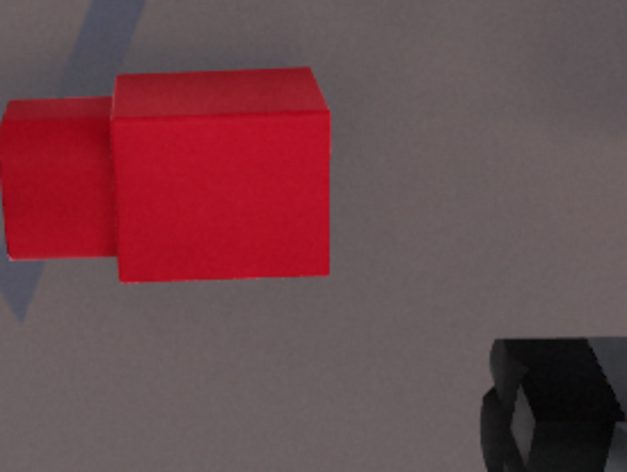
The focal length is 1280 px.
The segment joining the red block at (x=85, y=182) and the spot at (x=236, y=195) has a length of 27 mm.
The segment joining the spot at (x=120, y=83) and the spot at (x=143, y=202) has a length of 28 mm.
The segment joining the spot at (x=298, y=202) and the spot at (x=504, y=386) has a length of 84 mm.
The segment joining the spot at (x=227, y=127) and the spot at (x=133, y=111) has a length of 17 mm.
Of the two, the spot at (x=298, y=202) and the spot at (x=504, y=386), the one nearest the camera is the spot at (x=504, y=386).
The camera is separated from the red block at (x=85, y=182) by 221 mm.
The camera sees the spot at (x=133, y=111) at a depth of 220 mm.
